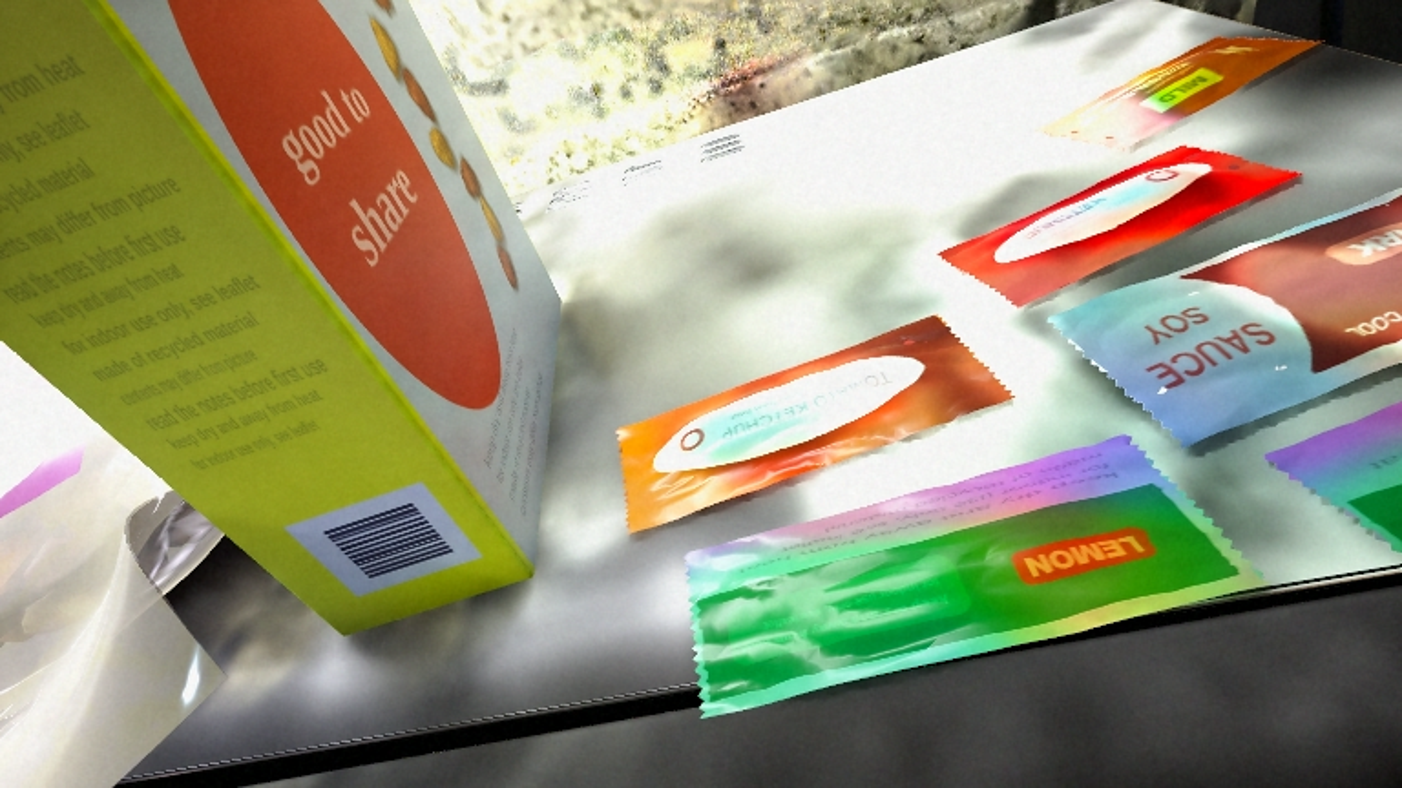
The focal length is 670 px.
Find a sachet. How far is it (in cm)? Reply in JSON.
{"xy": [1101, 221], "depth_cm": 17.5}
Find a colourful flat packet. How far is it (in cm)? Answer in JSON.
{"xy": [899, 601], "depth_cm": 11.3}
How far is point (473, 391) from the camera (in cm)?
14.6
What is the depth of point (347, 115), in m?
0.13
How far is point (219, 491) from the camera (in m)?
0.12
